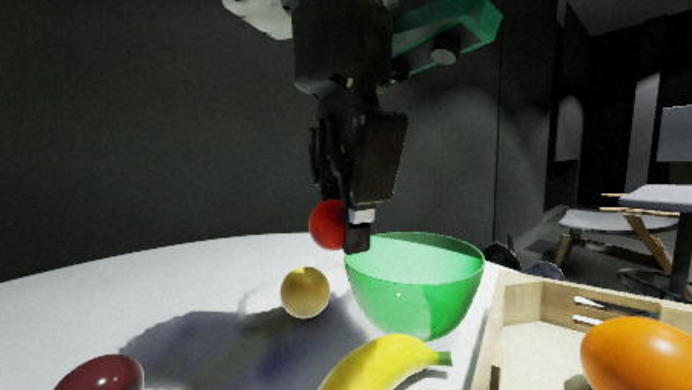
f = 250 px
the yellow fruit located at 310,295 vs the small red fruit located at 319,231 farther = The yellow fruit
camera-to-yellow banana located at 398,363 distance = 19.3cm
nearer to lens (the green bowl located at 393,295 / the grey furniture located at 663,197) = The green bowl
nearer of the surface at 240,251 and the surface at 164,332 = The surface at 164,332
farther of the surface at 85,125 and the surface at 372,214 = The surface at 85,125
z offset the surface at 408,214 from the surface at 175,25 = 67.6cm
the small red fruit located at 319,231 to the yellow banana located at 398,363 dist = 11.7cm
